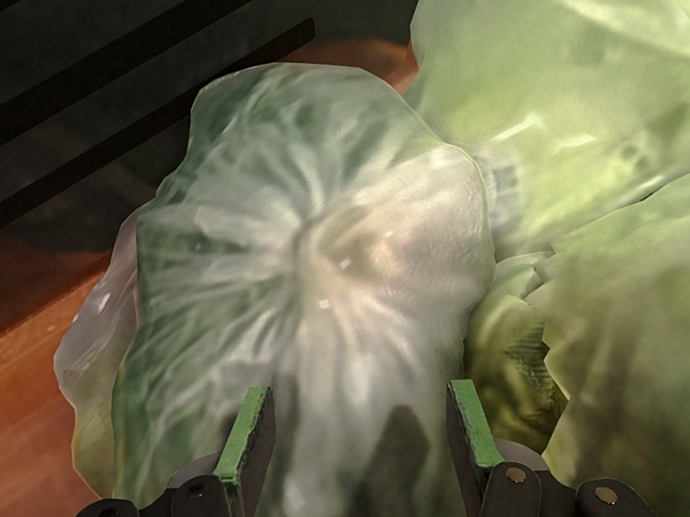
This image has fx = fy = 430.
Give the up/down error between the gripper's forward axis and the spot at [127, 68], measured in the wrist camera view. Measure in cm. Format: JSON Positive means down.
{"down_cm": -12.0}

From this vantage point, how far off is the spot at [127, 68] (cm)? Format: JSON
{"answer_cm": 21.8}

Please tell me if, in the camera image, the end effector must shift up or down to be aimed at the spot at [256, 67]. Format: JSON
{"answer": "up"}

